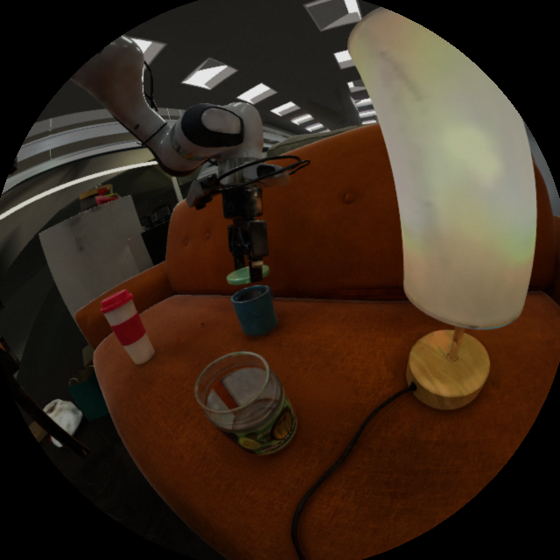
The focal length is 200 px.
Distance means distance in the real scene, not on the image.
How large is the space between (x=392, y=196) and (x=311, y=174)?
22.2cm

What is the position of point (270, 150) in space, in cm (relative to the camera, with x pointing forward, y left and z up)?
(86.2, 4.6, 64.6)

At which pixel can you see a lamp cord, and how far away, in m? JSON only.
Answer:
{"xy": [374, 412], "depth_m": 0.165}

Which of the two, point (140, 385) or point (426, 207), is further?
point (140, 385)

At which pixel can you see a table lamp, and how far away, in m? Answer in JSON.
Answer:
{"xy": [445, 383], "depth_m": 0.151}

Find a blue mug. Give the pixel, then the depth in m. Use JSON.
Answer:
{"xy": [256, 319], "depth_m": 0.385}

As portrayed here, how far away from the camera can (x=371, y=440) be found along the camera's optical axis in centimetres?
15.4

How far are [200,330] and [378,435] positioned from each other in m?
0.463

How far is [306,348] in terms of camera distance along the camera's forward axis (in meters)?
0.333

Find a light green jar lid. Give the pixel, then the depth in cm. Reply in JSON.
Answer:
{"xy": [244, 276], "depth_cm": 35.8}

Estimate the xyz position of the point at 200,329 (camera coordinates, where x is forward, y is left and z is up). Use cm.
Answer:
(49.5, 21.1, -13.2)

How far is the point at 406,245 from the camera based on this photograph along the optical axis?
0.150m

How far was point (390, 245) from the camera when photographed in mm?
362

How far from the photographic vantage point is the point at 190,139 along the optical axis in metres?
0.223

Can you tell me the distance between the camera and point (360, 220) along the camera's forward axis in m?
0.395

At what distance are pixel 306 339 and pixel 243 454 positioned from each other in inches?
8.98

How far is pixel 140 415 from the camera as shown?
253mm

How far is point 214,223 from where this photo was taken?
686 mm

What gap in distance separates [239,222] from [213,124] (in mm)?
179

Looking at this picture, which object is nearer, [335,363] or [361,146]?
[335,363]

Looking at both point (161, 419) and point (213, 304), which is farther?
point (213, 304)
